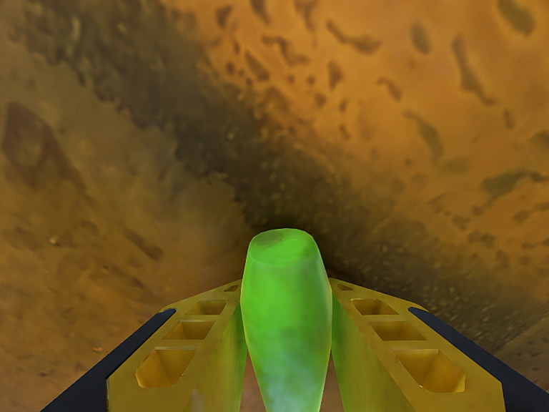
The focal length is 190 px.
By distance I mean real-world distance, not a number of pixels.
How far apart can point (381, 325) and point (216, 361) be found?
0.046 meters

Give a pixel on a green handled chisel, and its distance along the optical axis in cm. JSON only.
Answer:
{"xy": [279, 307], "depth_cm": 5.5}

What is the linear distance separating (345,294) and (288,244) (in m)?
0.031

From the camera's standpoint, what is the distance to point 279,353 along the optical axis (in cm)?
5.8

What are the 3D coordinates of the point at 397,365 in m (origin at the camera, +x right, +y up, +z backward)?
(0.026, -0.033, -0.039)

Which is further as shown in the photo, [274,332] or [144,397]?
[274,332]

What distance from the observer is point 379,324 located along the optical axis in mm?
55

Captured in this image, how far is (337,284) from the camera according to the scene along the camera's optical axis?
7.9 centimetres

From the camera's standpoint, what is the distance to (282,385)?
6.4 cm

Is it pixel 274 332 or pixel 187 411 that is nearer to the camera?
pixel 187 411

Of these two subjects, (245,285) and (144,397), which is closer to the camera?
(144,397)

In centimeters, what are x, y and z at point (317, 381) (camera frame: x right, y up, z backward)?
(1.5, -6.4, -6.8)

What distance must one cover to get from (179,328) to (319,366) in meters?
0.049

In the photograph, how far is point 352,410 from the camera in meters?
0.058

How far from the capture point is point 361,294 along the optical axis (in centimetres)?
7.0

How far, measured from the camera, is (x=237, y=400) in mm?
65

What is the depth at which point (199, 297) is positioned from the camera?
7.1cm

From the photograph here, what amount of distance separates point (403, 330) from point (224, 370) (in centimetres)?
5.3
